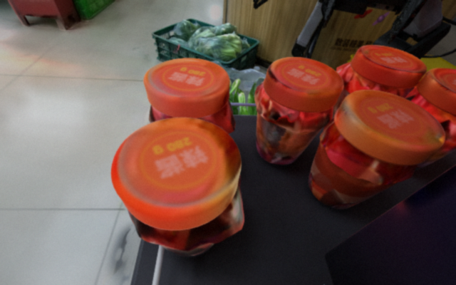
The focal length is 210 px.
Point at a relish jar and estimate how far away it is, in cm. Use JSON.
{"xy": [283, 106], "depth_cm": 23.2}
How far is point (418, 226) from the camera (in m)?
0.130
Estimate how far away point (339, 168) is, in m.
0.215
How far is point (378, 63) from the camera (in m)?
0.269
